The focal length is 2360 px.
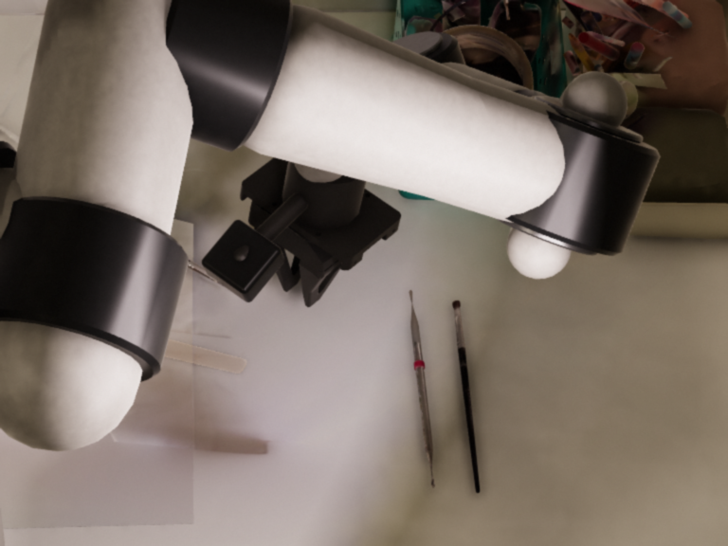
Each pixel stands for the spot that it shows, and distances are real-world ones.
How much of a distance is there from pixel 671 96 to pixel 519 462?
0.335m

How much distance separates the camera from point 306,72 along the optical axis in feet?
3.860

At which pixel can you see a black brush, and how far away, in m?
(475, 465), 1.732 m

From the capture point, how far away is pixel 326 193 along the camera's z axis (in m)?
1.647

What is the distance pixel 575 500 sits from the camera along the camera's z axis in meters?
1.724

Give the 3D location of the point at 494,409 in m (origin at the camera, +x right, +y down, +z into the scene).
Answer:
(0.098, 0.102, 1.768)

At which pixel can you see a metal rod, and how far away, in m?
(423, 393), 1.764 m

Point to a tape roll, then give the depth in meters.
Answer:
[485,39], 1.873 meters

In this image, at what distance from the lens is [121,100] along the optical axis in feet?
3.729

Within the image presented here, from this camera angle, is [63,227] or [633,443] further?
[633,443]

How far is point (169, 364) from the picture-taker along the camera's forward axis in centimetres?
177.4

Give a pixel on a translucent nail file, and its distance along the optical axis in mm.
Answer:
(193, 352), 1778 mm

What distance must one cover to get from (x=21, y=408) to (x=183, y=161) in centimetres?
15.2

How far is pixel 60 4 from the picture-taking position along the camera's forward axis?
1.163m

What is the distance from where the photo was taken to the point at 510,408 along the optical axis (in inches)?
69.65

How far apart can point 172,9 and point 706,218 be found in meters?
0.780

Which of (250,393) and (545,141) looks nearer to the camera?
(545,141)

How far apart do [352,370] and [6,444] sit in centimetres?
26.4

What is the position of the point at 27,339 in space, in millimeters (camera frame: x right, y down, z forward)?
(-157, 31, 1103)

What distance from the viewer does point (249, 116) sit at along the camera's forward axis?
1.174 metres

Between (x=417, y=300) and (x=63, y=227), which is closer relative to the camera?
(x=63, y=227)
